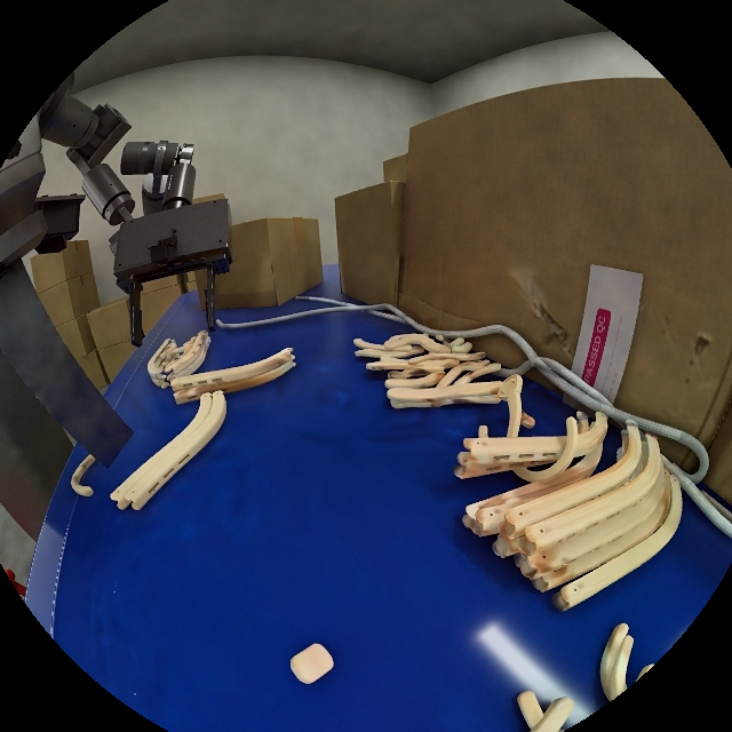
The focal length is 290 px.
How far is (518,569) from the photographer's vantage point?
3.65 inches

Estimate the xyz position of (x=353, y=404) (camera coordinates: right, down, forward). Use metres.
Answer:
(-0.009, 0.030, 0.222)

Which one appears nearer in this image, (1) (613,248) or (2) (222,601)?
(2) (222,601)

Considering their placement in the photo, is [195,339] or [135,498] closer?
[135,498]

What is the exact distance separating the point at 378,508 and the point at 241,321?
0.407 metres

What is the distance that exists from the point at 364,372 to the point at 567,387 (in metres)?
0.179

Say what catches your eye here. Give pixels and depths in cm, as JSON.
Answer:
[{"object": "beige bar", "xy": [585, 515], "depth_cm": 8.3}, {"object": "folded hanger", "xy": [201, 336], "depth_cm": 33.1}, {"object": "carton", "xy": [380, 248], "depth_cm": 40.6}]

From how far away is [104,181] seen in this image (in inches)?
15.28

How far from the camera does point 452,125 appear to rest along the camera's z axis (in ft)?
0.805

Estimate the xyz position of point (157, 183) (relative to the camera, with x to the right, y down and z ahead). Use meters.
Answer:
(-0.360, -0.315, 0.329)

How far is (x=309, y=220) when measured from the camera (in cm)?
60.0

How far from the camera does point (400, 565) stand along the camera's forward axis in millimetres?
104

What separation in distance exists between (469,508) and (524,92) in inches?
13.82

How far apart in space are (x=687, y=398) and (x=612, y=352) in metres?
0.072

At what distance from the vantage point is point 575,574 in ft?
0.247

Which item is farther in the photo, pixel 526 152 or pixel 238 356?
pixel 238 356

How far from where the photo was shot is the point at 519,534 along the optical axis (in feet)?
0.293

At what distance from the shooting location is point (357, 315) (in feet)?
1.428
